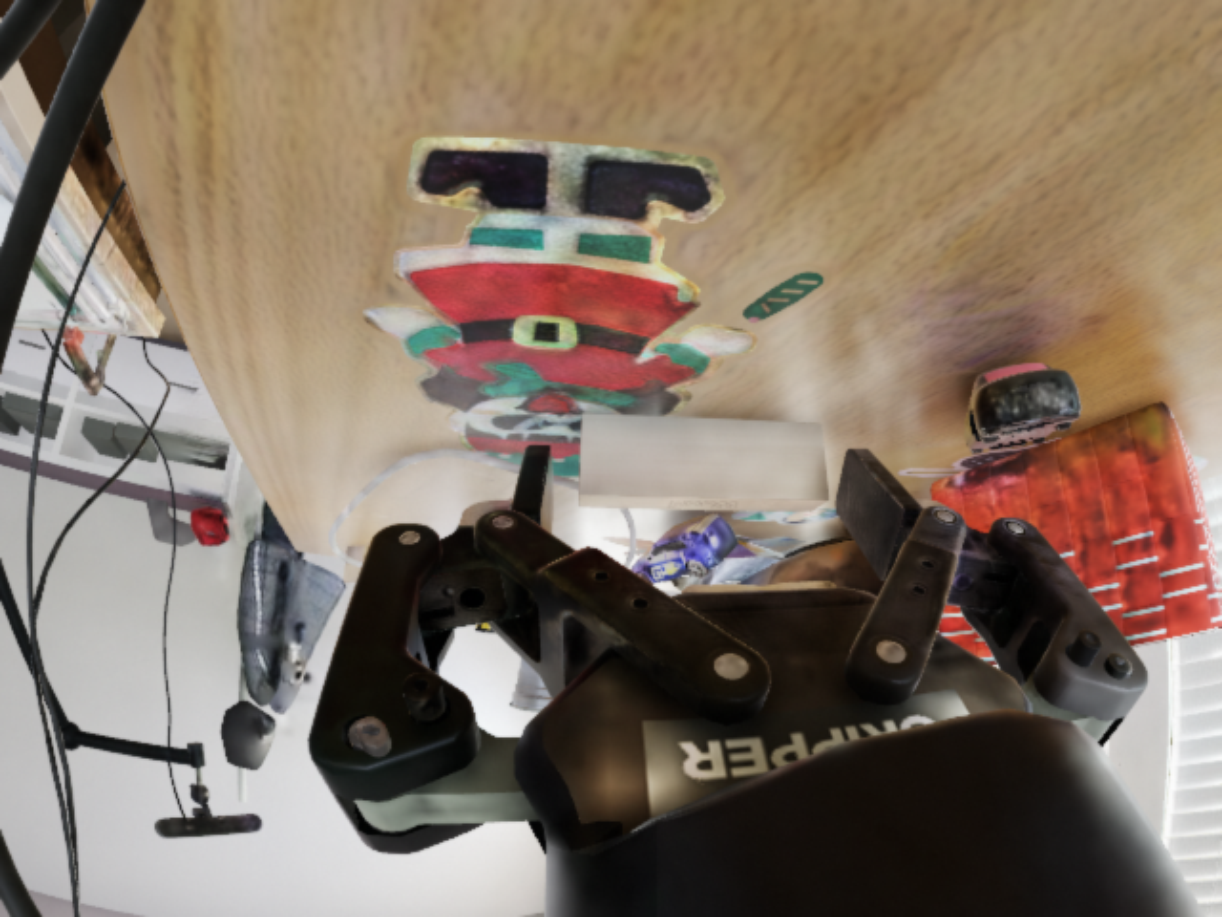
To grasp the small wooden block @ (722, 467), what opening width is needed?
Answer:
2.8 cm
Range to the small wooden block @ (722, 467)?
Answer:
16.8 cm
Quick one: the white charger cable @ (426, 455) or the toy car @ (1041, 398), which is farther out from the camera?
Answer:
the white charger cable
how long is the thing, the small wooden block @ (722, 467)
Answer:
7.5 cm
